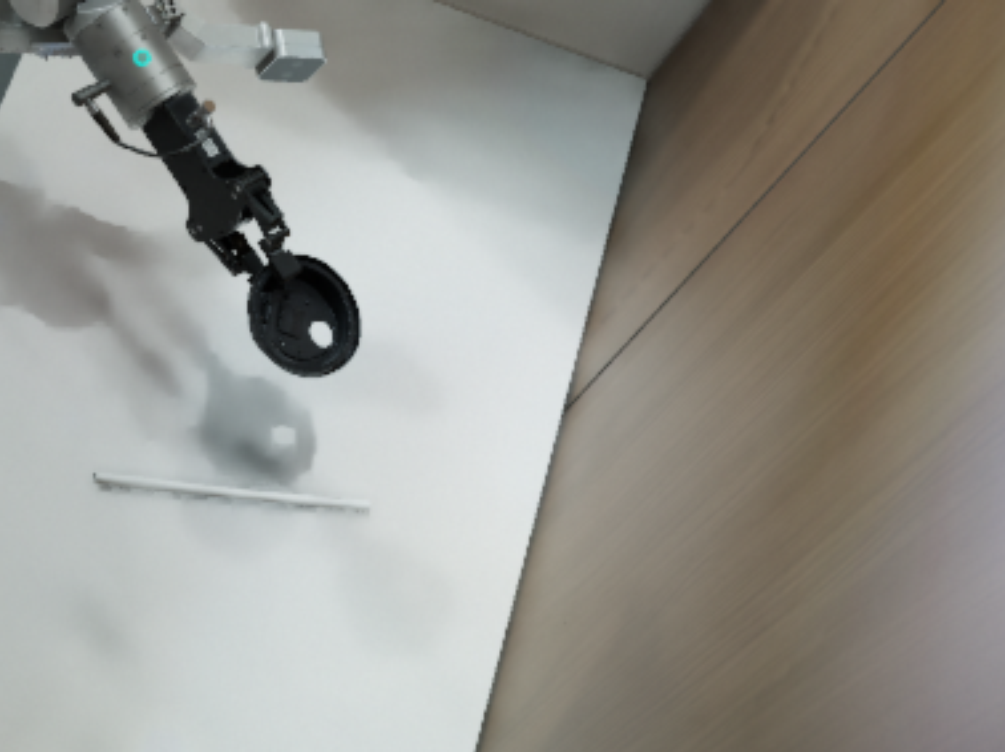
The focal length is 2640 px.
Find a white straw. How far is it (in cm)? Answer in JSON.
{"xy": [144, 482], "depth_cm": 192.7}
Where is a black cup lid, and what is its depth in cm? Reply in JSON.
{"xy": [291, 352], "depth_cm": 186.8}
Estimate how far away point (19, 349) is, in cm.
194.4
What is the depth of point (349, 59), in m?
2.19
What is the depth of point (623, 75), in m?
2.30
